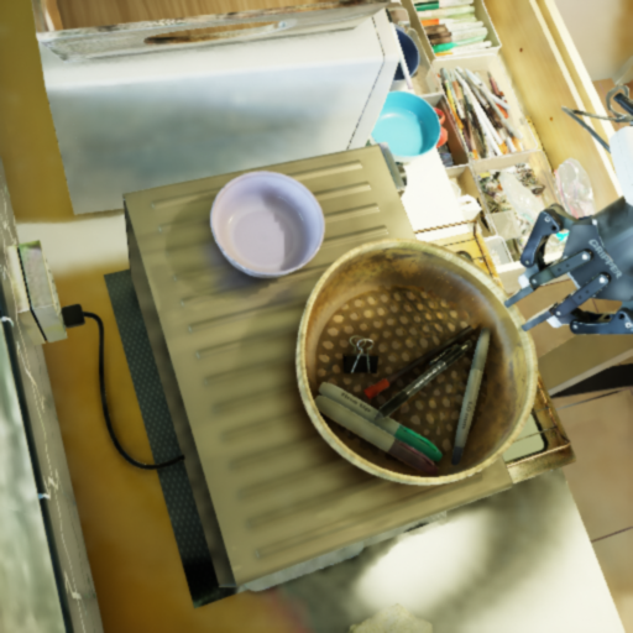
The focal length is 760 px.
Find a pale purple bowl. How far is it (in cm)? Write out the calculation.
Pixel: (287, 216)
Edges: (219, 247), (316, 198)
Size in pixels = √((316 - 219)² + (247 - 198)²) = 109 px
Real size ≈ 11.4 cm
Distance from the camera = focal length × real size / size in pixels = 760 × 11.4 / 109 = 79.5 cm
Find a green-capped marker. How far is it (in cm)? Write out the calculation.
Pixel: (359, 411)
Edges: (321, 385), (441, 456)
Size in pixels = √((441 - 321)² + (456 - 385)²) = 139 px
Real size ≈ 13.8 cm
Distance from the camera = focal length × real size / size in pixels = 760 × 13.8 / 139 = 75.5 cm
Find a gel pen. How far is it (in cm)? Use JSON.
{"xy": [388, 408], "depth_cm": 74.0}
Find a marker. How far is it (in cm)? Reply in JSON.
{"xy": [416, 459], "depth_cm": 73.6}
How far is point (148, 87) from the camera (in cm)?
80.3
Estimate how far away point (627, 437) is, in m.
2.139
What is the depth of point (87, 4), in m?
0.797
